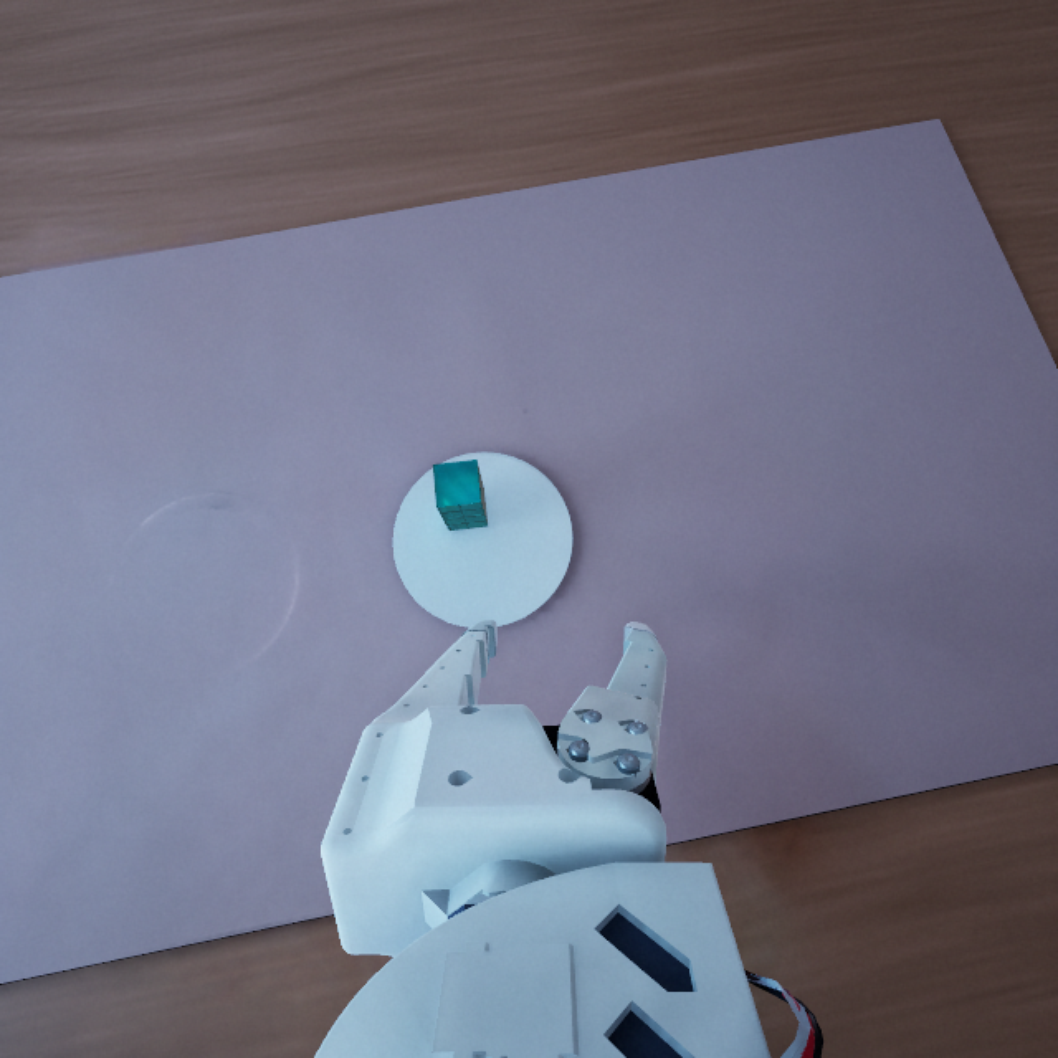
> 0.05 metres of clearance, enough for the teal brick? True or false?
true
